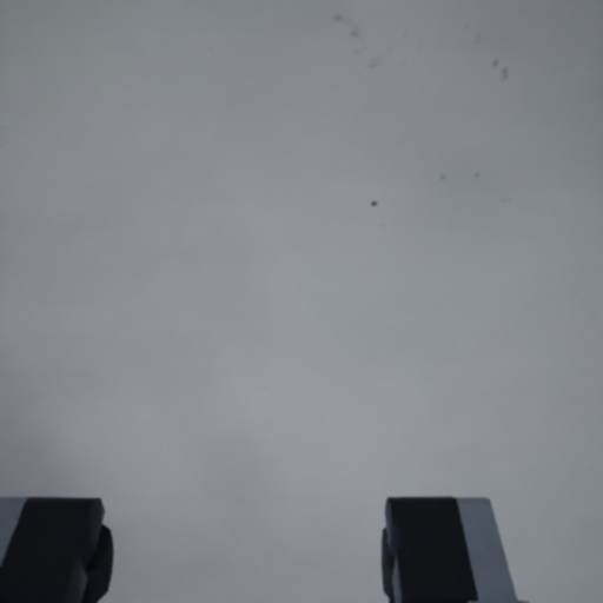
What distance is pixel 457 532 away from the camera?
95 millimetres

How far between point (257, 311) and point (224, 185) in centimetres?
3.9

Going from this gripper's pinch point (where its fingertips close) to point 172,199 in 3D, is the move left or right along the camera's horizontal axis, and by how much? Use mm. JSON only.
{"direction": "left", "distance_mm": 22}

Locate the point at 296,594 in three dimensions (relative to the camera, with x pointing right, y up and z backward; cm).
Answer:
(-0.2, -11.6, -27.6)

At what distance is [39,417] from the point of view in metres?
0.214

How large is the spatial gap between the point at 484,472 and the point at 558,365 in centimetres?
5.0

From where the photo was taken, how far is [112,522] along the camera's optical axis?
247mm

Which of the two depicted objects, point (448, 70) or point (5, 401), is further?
point (5, 401)

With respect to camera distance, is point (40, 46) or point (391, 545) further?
point (40, 46)

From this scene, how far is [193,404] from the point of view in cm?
21.0

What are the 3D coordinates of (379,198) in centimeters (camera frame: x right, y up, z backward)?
(1.9, 2.4, -16.6)

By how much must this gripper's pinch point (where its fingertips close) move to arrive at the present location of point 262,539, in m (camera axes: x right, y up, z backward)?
(-0.006, -0.054, -0.146)

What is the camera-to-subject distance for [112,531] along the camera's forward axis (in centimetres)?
25.1

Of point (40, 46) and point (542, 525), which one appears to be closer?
point (40, 46)

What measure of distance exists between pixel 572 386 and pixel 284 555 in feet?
0.405

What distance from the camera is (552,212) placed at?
0.168 m

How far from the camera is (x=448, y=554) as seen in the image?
0.092 metres

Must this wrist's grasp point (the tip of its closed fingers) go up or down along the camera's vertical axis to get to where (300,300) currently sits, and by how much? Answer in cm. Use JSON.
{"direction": "up", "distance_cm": 3.3}

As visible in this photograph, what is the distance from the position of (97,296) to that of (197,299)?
0.087 ft

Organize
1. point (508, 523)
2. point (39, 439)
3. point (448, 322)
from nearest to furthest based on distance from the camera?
point (448, 322) → point (39, 439) → point (508, 523)

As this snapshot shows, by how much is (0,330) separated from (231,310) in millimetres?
64

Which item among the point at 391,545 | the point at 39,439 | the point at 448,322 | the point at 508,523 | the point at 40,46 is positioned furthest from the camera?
the point at 508,523

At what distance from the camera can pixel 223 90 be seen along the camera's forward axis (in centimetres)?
15.0

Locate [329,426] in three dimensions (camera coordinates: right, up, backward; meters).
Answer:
(0.009, -0.039, -0.216)

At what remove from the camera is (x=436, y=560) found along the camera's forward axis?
91 mm

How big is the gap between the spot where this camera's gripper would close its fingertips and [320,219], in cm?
8.3

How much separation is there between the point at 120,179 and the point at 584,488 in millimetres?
179
